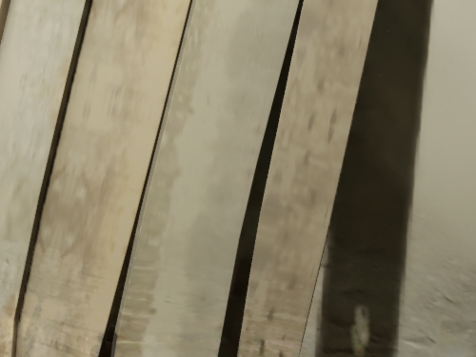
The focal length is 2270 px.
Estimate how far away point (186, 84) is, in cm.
235.7
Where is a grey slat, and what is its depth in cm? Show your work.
Pixel: (216, 132)
Opposite edges: (153, 158), (253, 179)
Apparent span = √((253 - 153)² + (179 - 158)²) = 102 px
Real span ≈ 11.1 cm
Distance from the camera = focal length · real span / apparent span = 2270 · 11.1 / 102 = 247.0 cm
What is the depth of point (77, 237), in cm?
241.1
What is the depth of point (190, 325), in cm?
243.1
